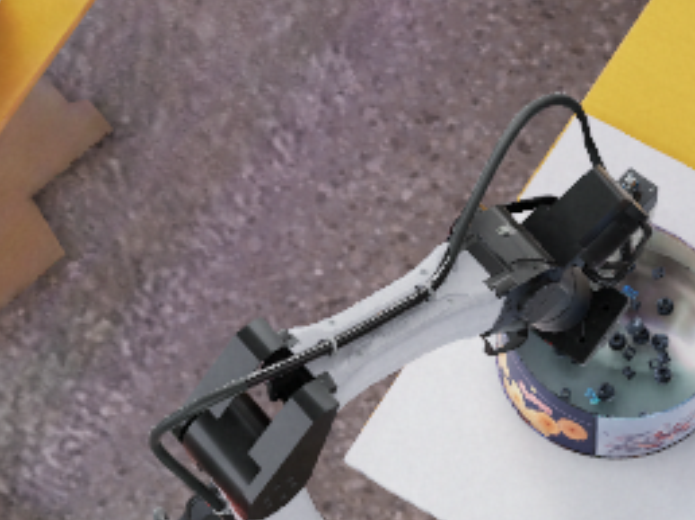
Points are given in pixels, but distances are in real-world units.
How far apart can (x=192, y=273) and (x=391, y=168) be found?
21.2 centimetres

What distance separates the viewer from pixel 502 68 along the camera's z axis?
5.177m

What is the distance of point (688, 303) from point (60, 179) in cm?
86.8

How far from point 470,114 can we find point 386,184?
105 millimetres

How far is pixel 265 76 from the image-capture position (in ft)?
17.029

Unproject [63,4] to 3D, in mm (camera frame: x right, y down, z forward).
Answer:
(-241, -217, 4670)

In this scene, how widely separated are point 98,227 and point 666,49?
74.7 centimetres

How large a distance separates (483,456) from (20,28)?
0.566m

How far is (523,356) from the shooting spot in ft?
14.700

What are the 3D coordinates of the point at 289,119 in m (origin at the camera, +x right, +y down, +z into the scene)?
(-0.054, -0.131, 5.169)

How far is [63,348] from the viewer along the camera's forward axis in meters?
5.083

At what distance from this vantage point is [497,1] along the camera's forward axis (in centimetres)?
520.8

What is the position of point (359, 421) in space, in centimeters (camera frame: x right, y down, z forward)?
(1.1, 14.8, 503.2)

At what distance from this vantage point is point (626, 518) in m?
4.422

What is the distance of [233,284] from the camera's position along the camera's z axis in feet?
16.728

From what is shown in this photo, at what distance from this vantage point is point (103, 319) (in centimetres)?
509.2

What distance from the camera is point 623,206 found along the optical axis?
4148 mm
